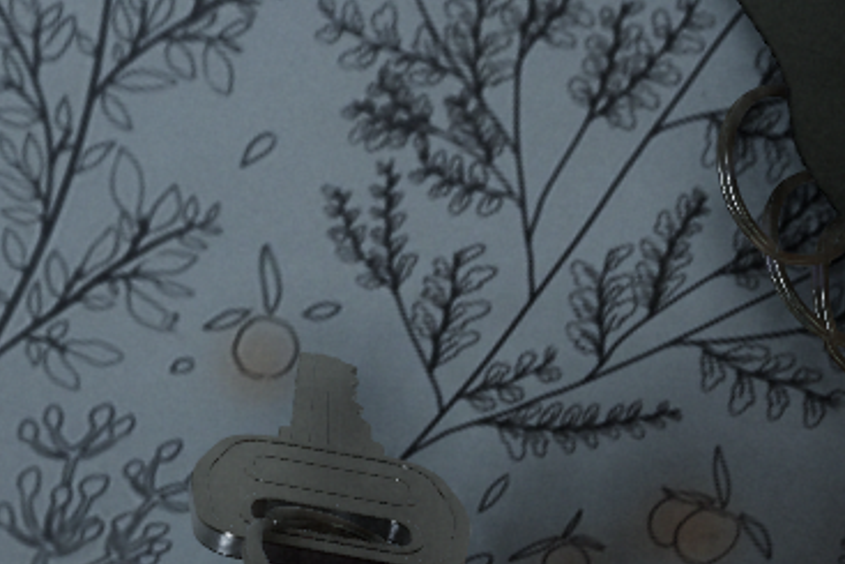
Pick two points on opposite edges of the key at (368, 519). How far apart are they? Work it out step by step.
Real span ≈ 2.5 cm
Edge pixels: (191, 514), (469, 522)
Apparent span = √((469 − 191)² + (522 − 514)²) = 278 px
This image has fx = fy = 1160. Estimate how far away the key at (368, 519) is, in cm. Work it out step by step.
Distance = focal length × real span / apparent span = 1160 × 2.5 / 278 = 10.4 cm
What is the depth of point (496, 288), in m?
0.156
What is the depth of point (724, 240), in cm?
15.4
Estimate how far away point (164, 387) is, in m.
0.160
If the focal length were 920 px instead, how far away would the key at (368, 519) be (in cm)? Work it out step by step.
Distance = focal length × real span / apparent span = 920 × 2.5 / 278 = 8.3 cm
